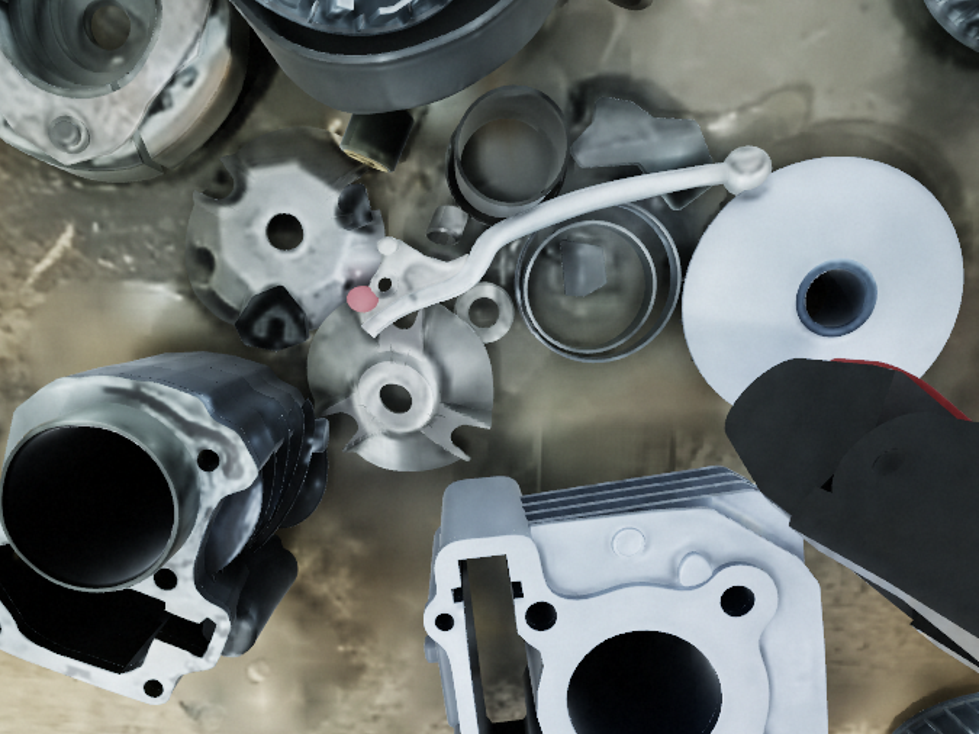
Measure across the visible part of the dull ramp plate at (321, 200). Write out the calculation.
True size ≈ 9.4 cm
Edge pixels: (203, 303), (362, 162)
Size in the image = √((362 - 203)² + (303 - 162)²) = 213 px
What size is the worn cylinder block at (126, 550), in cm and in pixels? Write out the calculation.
True size ≈ 13.5 cm
Edge pixels: (83, 681), (192, 352)
Size in the image = √((192 - 83)² + (681 - 352)²) = 347 px
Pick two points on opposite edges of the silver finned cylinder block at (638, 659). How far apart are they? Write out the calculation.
True size ≈ 12.5 cm
Edge pixels: (441, 675), (823, 645)
Size in the image = √((823 - 441)² + (675 - 645)²) = 383 px
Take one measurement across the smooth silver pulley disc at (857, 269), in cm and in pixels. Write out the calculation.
True size ≈ 10.6 cm
Edge pixels: (683, 294), (961, 255)
Size in the image = √((961 - 683)² + (294 - 255)²) = 281 px
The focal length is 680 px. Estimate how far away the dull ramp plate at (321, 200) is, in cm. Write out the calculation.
Depth = focal length × true size / size in the image = 680 × 9.4 / 213 = 30.0 cm
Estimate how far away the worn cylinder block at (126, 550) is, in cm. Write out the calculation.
Depth = focal length × true size / size in the image = 680 × 13.5 / 347 = 26.5 cm
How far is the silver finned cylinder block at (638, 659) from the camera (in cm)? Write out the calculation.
Depth = focal length × true size / size in the image = 680 × 12.5 / 383 = 22.2 cm
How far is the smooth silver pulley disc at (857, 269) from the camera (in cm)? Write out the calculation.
Depth = focal length × true size / size in the image = 680 × 10.6 / 281 = 25.7 cm
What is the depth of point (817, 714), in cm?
22.5
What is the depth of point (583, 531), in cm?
21.8
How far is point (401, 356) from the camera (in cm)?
28.8
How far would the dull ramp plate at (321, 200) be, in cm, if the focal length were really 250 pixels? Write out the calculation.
Depth = focal length × true size / size in the image = 250 × 9.4 / 213 = 11.0 cm
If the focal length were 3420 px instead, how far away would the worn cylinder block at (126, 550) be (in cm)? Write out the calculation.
Depth = focal length × true size / size in the image = 3420 × 13.5 / 347 = 133.1 cm
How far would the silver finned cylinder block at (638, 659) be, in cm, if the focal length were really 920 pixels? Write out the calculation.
Depth = focal length × true size / size in the image = 920 × 12.5 / 383 = 30.0 cm
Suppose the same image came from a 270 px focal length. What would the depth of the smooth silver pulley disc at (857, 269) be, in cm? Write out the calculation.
Depth = focal length × true size / size in the image = 270 × 10.6 / 281 = 10.2 cm
